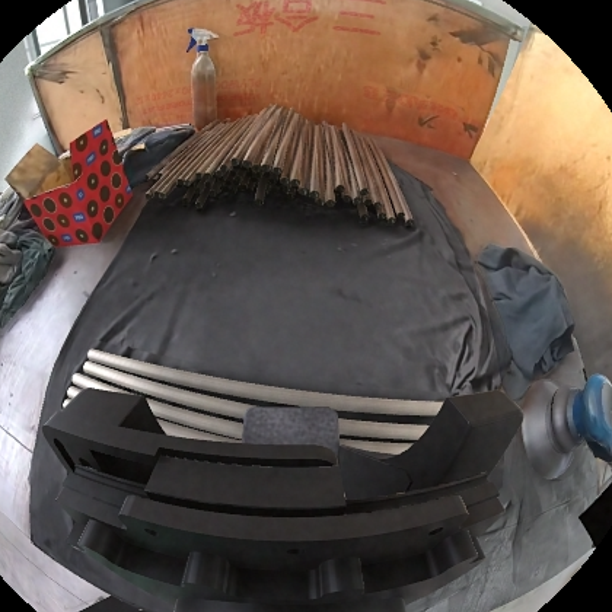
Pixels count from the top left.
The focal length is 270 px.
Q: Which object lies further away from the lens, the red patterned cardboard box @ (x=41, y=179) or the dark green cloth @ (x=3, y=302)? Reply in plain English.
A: Of the red patterned cardboard box @ (x=41, y=179) and the dark green cloth @ (x=3, y=302), the camera is farther from the red patterned cardboard box.
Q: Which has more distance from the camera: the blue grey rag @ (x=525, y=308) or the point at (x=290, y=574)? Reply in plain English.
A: Of the point at (x=290, y=574) and the blue grey rag @ (x=525, y=308), the camera is farther from the blue grey rag @ (x=525, y=308).
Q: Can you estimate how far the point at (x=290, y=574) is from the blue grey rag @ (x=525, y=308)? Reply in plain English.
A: Going straight from the blue grey rag @ (x=525, y=308) to the point at (x=290, y=574) covers 35.9 centimeters.
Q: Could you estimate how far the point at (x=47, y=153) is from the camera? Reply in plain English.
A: Measured from the camera, the point at (x=47, y=153) is 24.8 centimeters away.
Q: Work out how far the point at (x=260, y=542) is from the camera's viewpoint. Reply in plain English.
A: The camera sees the point at (x=260, y=542) at a depth of 2.2 centimeters.
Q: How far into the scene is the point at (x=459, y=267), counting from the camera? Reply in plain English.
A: In camera coordinates, the point at (x=459, y=267) has a depth of 32.2 centimeters.
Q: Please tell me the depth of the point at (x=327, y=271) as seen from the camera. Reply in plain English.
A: From the viewpoint of this photo, the point at (x=327, y=271) is 29.6 centimeters away.
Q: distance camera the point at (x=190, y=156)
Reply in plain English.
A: The point at (x=190, y=156) appears at a camera distance of 40.1 centimeters.
